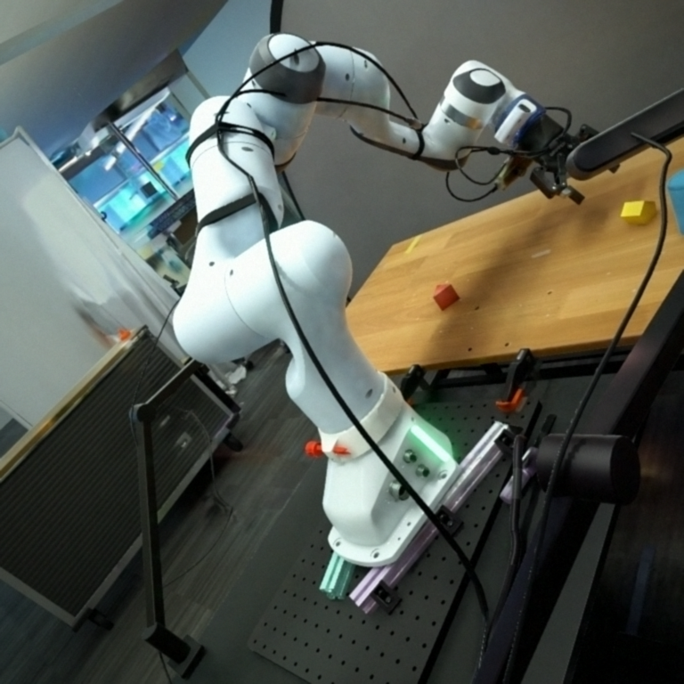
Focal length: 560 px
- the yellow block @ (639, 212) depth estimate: 97 cm
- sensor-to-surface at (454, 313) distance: 118 cm
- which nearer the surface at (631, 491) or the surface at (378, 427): the surface at (631, 491)
